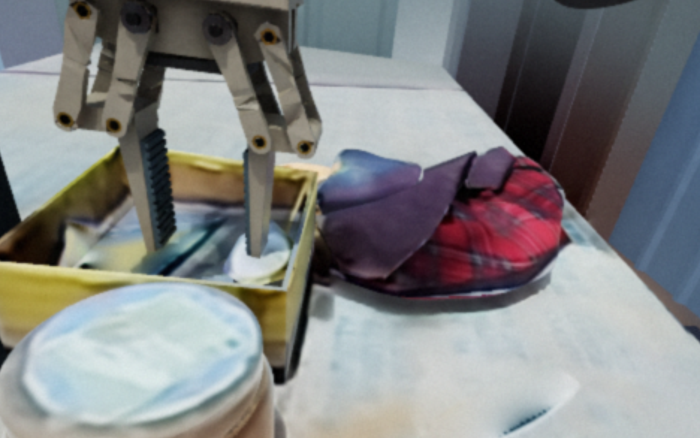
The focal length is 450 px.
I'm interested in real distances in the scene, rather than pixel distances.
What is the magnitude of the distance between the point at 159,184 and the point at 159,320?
73 millimetres

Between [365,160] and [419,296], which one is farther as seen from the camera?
[365,160]

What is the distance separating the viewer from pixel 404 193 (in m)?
0.390

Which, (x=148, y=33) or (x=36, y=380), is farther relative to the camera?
(x=148, y=33)

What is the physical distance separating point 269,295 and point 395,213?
172 millimetres

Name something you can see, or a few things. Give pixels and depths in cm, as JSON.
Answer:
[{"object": "purple sheets", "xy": [383, 226], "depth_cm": 33.5}]

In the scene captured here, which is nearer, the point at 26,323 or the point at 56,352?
the point at 56,352

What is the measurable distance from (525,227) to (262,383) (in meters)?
0.263

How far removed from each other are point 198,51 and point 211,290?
0.306 ft

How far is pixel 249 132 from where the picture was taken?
191mm

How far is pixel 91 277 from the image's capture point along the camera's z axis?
20.2cm

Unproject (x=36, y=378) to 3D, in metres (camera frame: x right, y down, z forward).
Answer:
(-0.094, 0.049, 0.143)

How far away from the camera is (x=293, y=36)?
191 millimetres

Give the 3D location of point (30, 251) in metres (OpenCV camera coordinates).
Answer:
(-0.152, 0.016, 0.232)

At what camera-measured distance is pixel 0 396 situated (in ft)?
0.452

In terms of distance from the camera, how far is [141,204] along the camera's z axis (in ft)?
0.704

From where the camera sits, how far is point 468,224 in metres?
0.346

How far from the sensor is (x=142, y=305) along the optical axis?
6.93 inches
